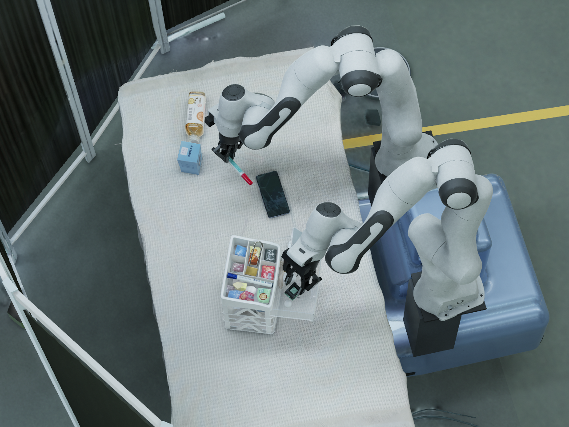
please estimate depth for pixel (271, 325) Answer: 422 cm
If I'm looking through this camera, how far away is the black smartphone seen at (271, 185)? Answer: 452 cm
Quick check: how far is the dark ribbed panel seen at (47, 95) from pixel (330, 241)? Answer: 141 cm
